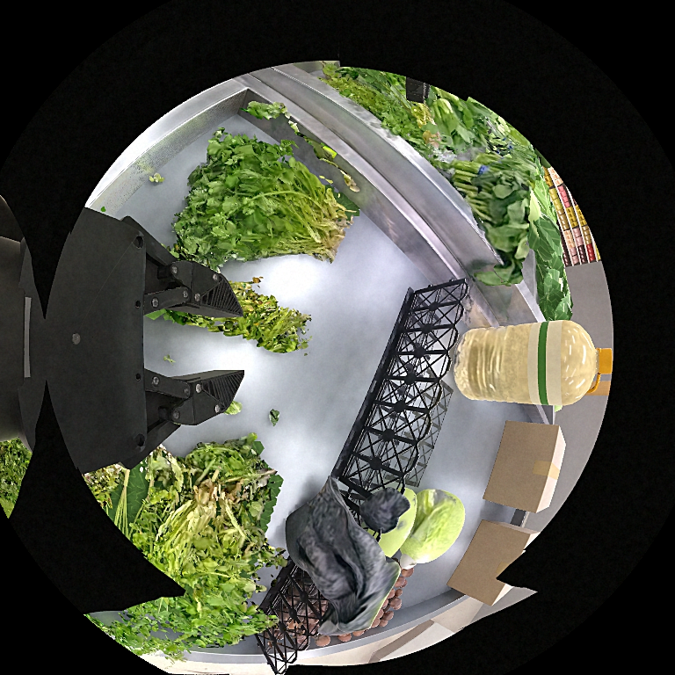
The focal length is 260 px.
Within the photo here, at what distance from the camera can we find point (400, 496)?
0.844ft

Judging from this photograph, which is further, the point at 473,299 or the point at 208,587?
the point at 473,299

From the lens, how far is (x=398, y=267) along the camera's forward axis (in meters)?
0.455

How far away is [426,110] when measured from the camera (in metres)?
0.330

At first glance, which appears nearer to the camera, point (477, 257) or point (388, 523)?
point (388, 523)

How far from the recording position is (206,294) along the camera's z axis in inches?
5.45

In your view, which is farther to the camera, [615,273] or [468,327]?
[468,327]

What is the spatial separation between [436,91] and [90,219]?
864mm

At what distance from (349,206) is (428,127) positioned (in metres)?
0.199

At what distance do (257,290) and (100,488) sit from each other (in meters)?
0.305

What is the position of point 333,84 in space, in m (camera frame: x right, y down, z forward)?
(-0.007, -0.467, 0.316)

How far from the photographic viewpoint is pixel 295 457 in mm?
323

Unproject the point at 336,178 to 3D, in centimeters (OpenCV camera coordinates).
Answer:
(-0.2, -26.0, 37.0)

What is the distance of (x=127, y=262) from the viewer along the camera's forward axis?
62 mm

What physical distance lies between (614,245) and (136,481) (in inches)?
14.24

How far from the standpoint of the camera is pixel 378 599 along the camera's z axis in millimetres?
179

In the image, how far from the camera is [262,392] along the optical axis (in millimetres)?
307
